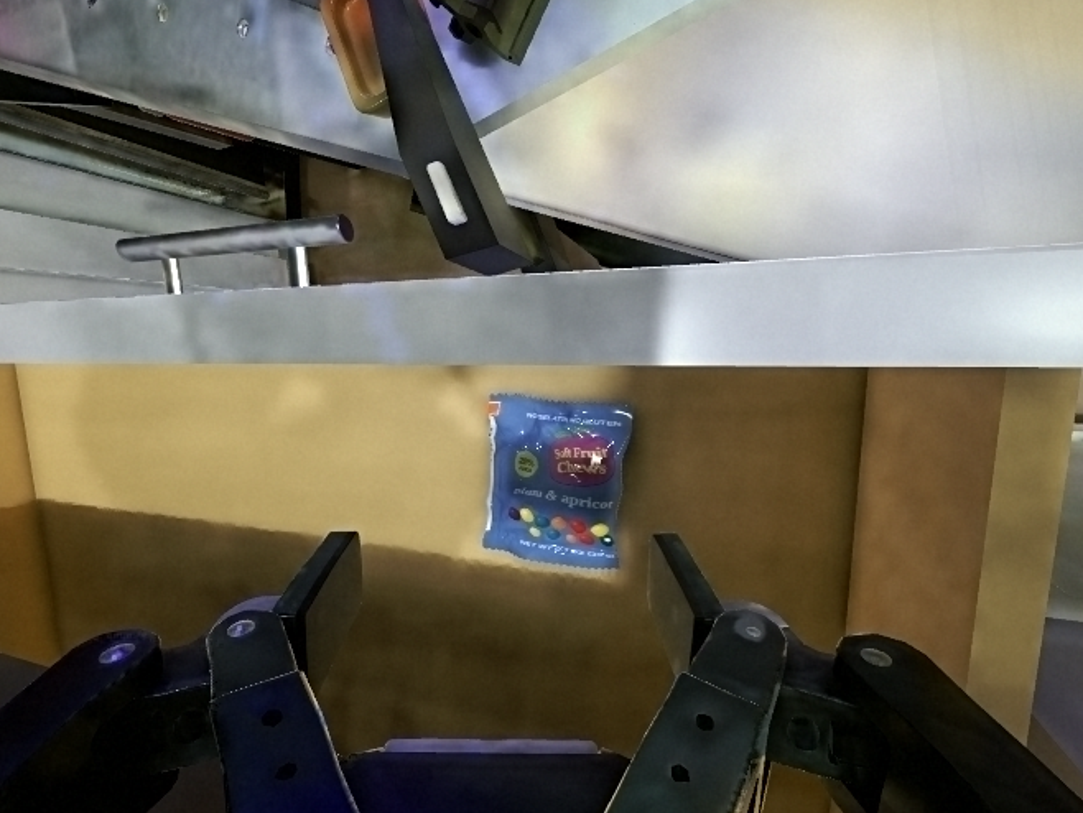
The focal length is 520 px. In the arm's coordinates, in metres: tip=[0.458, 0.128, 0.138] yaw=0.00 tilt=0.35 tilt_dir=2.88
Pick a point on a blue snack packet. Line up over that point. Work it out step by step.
Blue snack packet: at (553, 494)
Spot straight below the gripper: (578, 467)
Error right in the image ≈ -0.011 m
Error up in the image ≈ -0.014 m
Image right, in the arm's axes = (cos(yaw), sin(yaw)) = (cos(0.00), sin(0.00)) = (1.000, 0.000)
Image up, in the arm's axes = (-sin(yaw), cos(yaw)) = (0.000, 1.000)
Move = error right * image right + error up * image up = -0.011 * (1.000, 0.000) + (-0.014) * (0.000, 1.000) = (-0.011, -0.014) m
Target = tip + move = (0.458, 0.128) + (-0.011, -0.014) = (0.447, 0.114) m
Distance to move = sqrt((-0.011)^2 + (-0.014)^2) = 0.018 m
Already lined up (within 0.02 m)? 0.018 < 0.02, so yes
